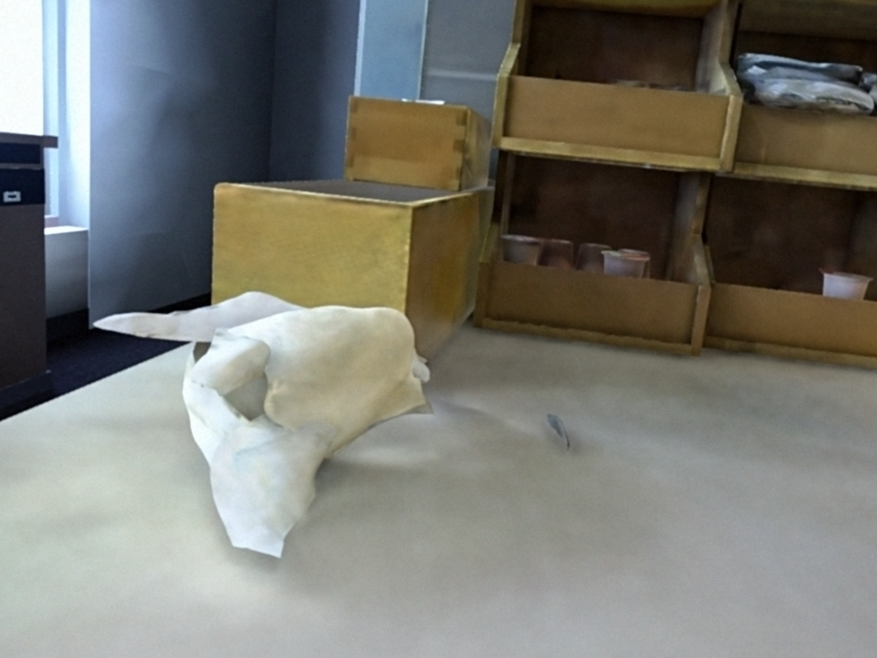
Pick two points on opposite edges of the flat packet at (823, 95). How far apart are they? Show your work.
Actual span ≈ 7.9 cm
Opposite edges: (756, 89), (872, 100)
Apparent span = √((872 - 756)² + (100 - 89)²) = 117 px
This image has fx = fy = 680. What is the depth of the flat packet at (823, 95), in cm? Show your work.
Distance from the camera = focal length × actual span / apparent span = 680 × 7.9 / 117 = 45.9 cm
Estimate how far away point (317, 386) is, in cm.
23.9
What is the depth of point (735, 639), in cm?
18.6
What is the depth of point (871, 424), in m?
0.38
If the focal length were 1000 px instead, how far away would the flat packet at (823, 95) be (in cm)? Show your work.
Distance from the camera = focal length × actual span / apparent span = 1000 × 7.9 / 117 = 67.5 cm
